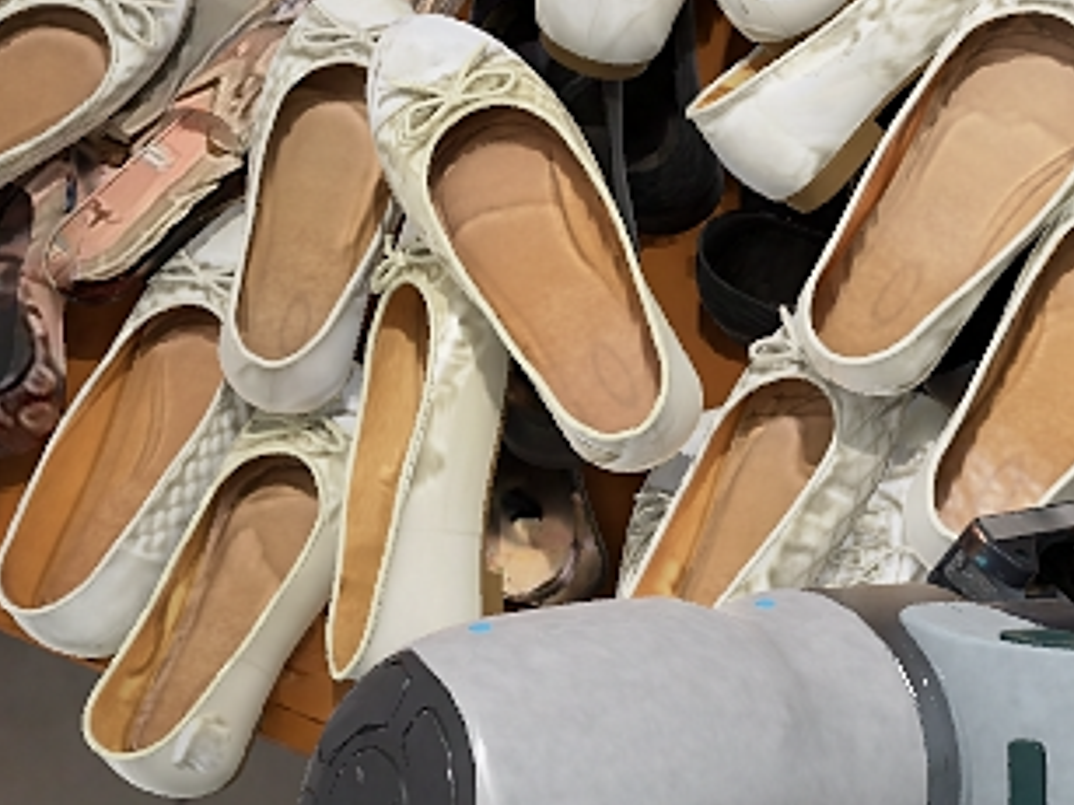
> Would a 0.15 m slot accommodate the white ballet flat @ 547,271 widthwise?
(A) No
(B) Yes
B
> Estimate the camera's range to the white ballet flat @ 547,271.
(A) 0.760 m
(B) 1.170 m
(C) 0.494 m
(D) 0.321 m
B
